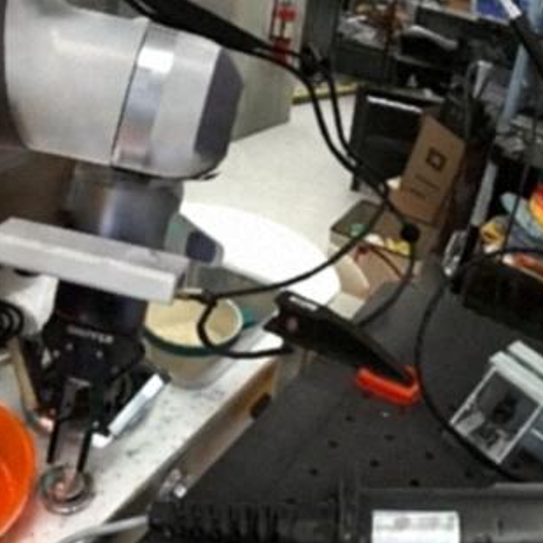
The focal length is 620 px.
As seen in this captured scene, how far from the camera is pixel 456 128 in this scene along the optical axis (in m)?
2.105

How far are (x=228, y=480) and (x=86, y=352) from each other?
0.649ft

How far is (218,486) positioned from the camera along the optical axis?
306 mm

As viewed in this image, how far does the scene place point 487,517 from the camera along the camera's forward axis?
0.780ft

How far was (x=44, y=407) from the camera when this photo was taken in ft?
1.521

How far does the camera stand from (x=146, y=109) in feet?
1.130

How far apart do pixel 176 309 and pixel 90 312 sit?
37.8cm

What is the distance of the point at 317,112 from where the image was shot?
448mm

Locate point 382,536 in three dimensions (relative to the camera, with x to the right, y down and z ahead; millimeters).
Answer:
(47, 109, 238)

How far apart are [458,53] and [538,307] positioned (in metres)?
0.911

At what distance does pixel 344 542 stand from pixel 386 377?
14.8 cm

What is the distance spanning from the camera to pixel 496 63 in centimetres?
194.6

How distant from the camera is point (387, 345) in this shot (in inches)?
17.33

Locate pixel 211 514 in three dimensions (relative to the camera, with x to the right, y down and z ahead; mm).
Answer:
(-26, 105, 254)

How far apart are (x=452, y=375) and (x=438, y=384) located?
0.018 m

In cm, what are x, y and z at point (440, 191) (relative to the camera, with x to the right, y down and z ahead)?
(58.4, -28.5, 210.1)

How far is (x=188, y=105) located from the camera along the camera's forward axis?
34.9 cm
